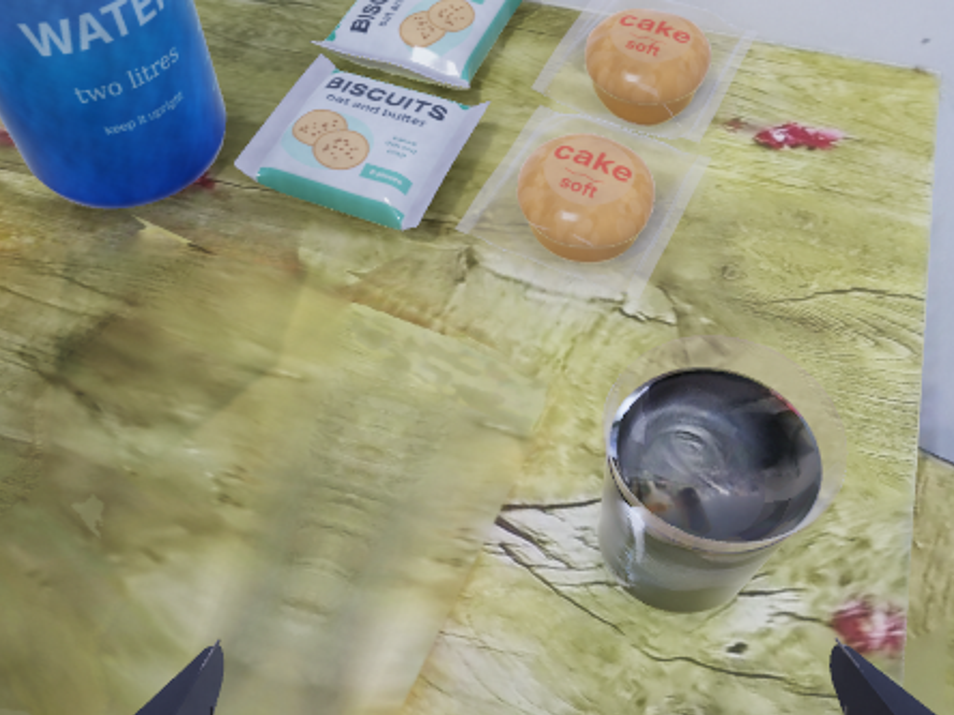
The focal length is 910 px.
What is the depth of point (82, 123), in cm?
40.7
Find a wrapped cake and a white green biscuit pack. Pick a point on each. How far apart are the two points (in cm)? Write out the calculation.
Wrapped cake: at (654, 93), depth ≈ 45.2 cm
White green biscuit pack: at (308, 155), depth ≈ 44.3 cm
Offset across the image ≈ 17.4 cm
Depth offset = 45.2 − 44.3 = 0.9 cm
Total distance = √(offset across the image² + depth offset²) = √(17.4² + 0.9²) = 17.4 cm
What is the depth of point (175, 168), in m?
0.448
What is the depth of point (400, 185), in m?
0.435
